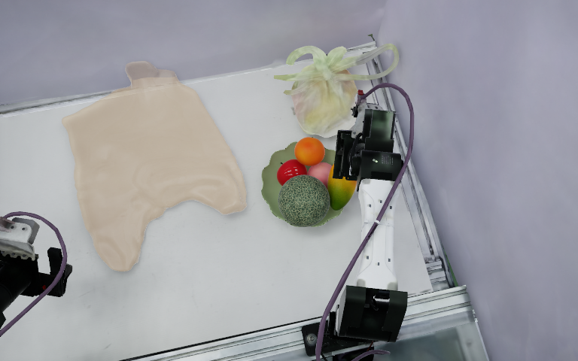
distance from camera to the tied light green bag seen at (323,80)	121.9 centimetres
the dark green round fruit seen at (301,197) real width	12.1 centimetres
estimated width of the orange fake fruit seen at (312,149)	7.5 centimetres
the dark green round fruit seen at (301,197) / the flat peach sheet seen at (127,144) distance	48.8 centimetres
sensor-to-flat peach sheet seen at (127,144) distance	123.4 centimetres
lens-to-orange fake fruit seen at (312,149) distance	115.0 centimetres
